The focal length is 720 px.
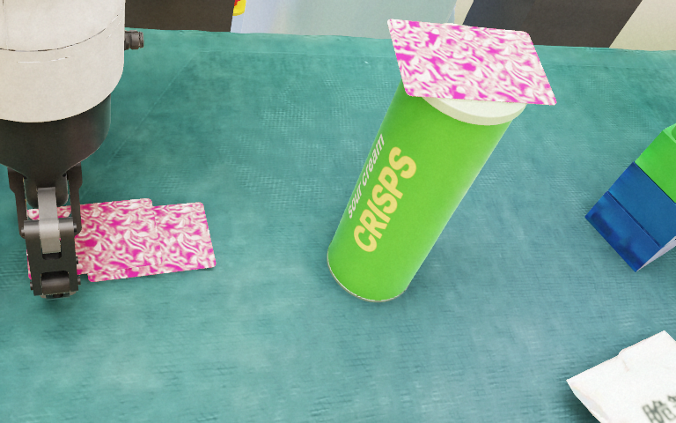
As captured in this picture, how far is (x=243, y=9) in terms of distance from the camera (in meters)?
1.31

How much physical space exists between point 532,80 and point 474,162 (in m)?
0.05

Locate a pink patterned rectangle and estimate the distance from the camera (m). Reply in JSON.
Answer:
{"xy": [444, 46], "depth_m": 0.393}

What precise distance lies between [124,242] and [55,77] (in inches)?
7.97

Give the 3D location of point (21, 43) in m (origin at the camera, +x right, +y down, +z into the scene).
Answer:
(-0.132, -0.070, 0.302)

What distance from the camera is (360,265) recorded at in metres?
0.50

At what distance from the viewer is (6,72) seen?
31.4 cm

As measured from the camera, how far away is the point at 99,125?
1.264 feet

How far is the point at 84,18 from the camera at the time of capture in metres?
0.31

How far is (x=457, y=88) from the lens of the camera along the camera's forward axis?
37.6 cm

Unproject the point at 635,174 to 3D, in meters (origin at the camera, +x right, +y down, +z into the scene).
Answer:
(0.237, -0.029, 0.575)

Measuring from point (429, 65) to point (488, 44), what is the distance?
1.80 inches

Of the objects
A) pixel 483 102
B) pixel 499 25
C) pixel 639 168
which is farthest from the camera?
pixel 499 25

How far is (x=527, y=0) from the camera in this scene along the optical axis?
2.953 ft

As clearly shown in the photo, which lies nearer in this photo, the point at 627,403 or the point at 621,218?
the point at 627,403

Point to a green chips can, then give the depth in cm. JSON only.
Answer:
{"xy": [388, 193], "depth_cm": 44.1}

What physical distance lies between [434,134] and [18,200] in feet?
0.78

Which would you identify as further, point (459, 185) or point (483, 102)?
point (459, 185)

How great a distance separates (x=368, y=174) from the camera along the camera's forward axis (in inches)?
17.85

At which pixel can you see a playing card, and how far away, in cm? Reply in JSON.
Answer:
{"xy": [178, 228], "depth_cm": 52.7}
